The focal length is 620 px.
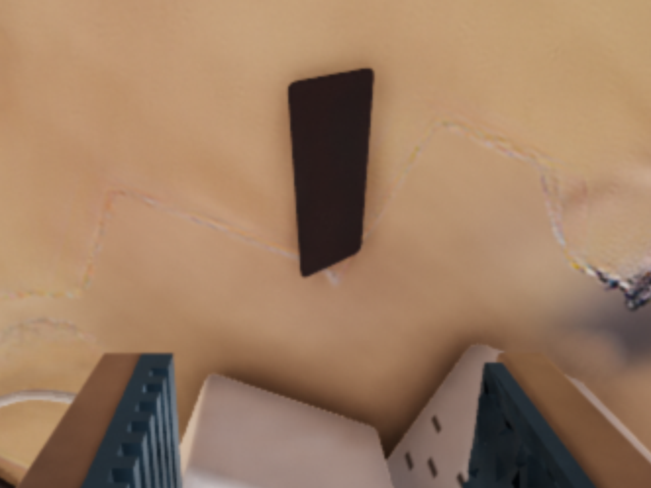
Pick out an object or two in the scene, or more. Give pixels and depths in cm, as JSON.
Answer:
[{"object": "flat black strip", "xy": [320, 222], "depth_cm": 16.0}]

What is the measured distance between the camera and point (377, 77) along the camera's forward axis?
15.4cm

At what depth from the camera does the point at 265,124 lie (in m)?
0.15

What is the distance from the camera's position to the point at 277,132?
0.510 feet

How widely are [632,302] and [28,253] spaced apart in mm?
161

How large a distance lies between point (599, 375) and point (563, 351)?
0.044 feet

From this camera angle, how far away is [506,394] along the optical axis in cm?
7.2

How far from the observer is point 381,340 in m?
0.17

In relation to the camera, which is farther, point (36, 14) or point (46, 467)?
point (36, 14)

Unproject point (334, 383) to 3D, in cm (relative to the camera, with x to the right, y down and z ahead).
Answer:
(0.2, 4.0, 17.5)

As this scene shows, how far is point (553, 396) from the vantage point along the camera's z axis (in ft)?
0.23

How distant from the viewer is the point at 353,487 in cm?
14.3

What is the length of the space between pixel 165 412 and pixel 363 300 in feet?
0.34

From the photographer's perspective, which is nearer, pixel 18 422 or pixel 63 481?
pixel 63 481

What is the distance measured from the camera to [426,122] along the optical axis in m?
0.16

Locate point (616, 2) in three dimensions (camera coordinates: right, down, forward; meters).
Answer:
(0.065, -0.053, 0.155)

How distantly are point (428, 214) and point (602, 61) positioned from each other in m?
0.05
